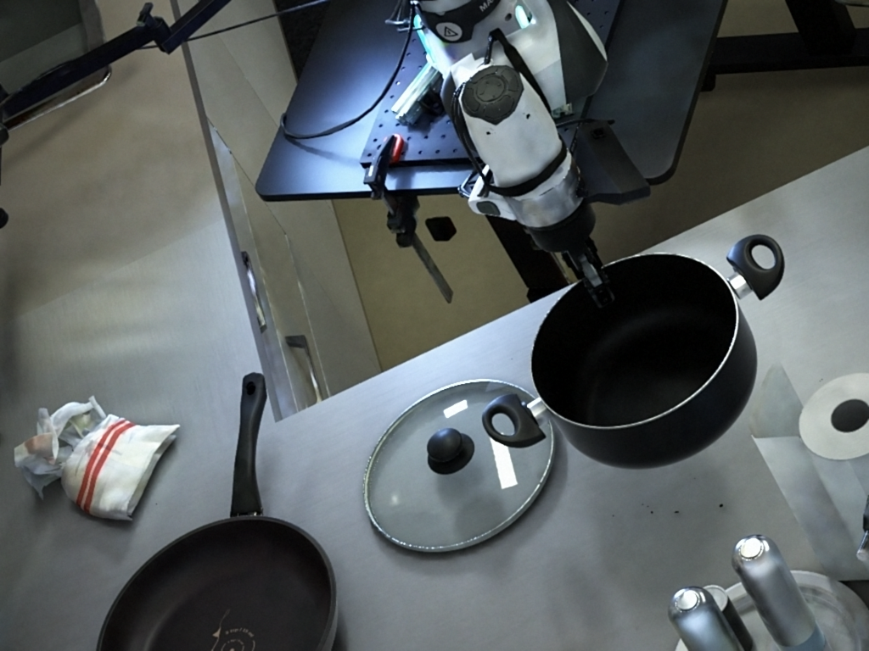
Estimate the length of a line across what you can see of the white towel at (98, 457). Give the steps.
True size ≈ 15.4 cm
Opposite edges: (34, 436), (150, 475)
Apparent size = √((150 − 34)² + (475 − 436)²) = 122 px
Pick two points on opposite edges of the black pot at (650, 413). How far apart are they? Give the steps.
True size ≈ 25.6 cm
Opposite edges: (544, 317), (756, 372)
Apparent size = √((756 − 544)² + (372 − 317)²) = 219 px
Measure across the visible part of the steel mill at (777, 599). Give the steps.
True size ≈ 5.0 cm
Opposite edges: (757, 611), (799, 588)
Apparent size = √((799 − 757)² + (611 − 588)²) = 48 px
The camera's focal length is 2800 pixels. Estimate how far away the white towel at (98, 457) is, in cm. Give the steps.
Depth = focal length × true size / apparent size = 2800 × 15.4 / 122 = 353.4 cm
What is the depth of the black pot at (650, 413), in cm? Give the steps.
Depth = focal length × true size / apparent size = 2800 × 25.6 / 219 = 327.3 cm
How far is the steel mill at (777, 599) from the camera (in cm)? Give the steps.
Depth = focal length × true size / apparent size = 2800 × 5.0 / 48 = 291.7 cm
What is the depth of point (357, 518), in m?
3.37
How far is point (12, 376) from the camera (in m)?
3.78
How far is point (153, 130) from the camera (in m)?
3.99
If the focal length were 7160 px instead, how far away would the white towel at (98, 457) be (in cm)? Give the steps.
Depth = focal length × true size / apparent size = 7160 × 15.4 / 122 = 903.8 cm
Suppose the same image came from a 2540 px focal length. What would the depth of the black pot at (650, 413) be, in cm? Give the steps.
Depth = focal length × true size / apparent size = 2540 × 25.6 / 219 = 296.9 cm
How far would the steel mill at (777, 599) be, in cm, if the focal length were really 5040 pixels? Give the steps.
Depth = focal length × true size / apparent size = 5040 × 5.0 / 48 = 525.0 cm
